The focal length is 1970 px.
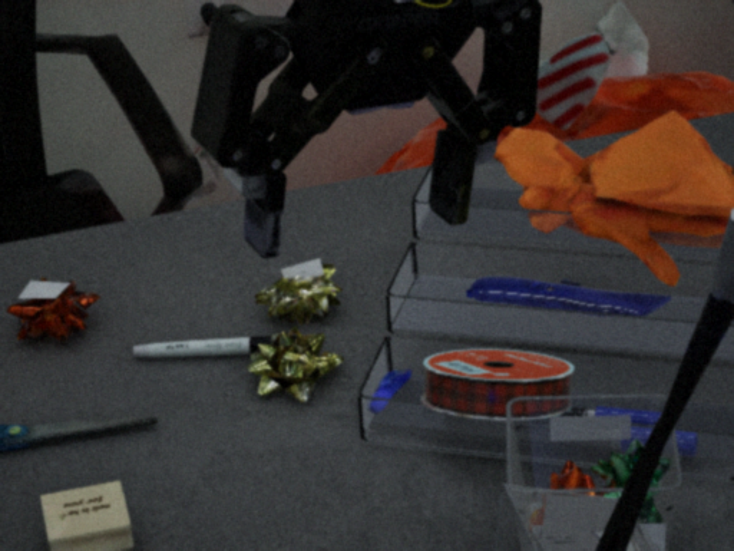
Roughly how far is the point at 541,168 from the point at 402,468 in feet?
0.842

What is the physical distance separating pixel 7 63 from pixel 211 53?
149.4cm

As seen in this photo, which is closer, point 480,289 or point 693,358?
point 693,358

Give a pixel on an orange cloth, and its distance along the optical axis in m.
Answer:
[615,195], 1.352 m

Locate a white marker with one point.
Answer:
[210,350]

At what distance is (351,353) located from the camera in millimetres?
1423

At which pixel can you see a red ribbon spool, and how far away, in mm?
(483, 370), 1274 mm

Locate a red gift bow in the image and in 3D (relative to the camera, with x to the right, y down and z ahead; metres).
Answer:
[48,306], at (-0.234, 0.023, 1.447)

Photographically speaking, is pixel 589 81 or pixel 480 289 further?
pixel 589 81

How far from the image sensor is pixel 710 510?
123.4 cm

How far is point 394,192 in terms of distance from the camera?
1641 millimetres

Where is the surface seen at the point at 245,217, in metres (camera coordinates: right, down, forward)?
(-0.050, -0.024, 0.820)

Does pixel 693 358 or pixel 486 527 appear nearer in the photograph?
pixel 693 358

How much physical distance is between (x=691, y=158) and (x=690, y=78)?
4.706 ft

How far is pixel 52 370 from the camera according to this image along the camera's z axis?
1.428 metres

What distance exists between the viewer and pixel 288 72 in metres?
0.802

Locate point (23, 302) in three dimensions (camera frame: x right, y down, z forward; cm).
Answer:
(-26.4, 2.0, 151.9)

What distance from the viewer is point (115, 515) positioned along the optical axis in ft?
4.020

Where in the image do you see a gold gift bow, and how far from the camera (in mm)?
[303, 368], 1370 mm

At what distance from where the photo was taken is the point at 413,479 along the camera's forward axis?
128.2 centimetres

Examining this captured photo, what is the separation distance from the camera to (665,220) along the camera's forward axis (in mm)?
1351

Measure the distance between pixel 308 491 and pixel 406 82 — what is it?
526 mm
